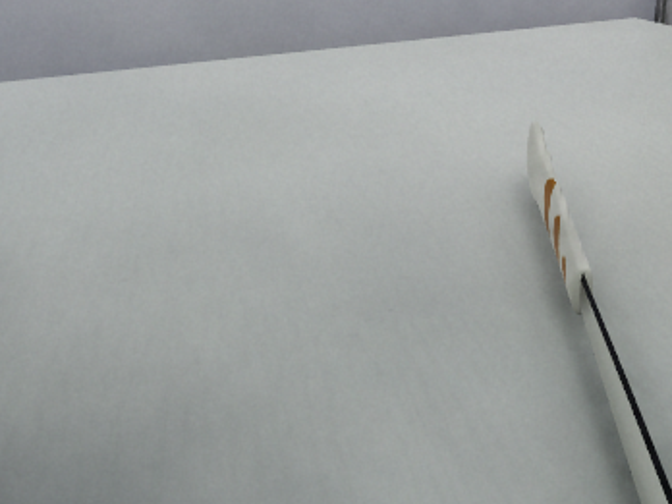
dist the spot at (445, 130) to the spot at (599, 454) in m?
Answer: Roughly 0.210 m.
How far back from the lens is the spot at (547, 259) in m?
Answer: Roughly 0.180 m.
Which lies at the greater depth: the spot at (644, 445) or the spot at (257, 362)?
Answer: The spot at (257, 362).
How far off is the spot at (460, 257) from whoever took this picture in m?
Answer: Roughly 0.189 m.
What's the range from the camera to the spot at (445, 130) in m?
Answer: Roughly 0.299 m.
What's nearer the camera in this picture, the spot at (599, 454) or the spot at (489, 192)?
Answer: The spot at (599, 454).
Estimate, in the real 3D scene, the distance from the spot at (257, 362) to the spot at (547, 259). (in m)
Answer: Roughly 0.087 m.
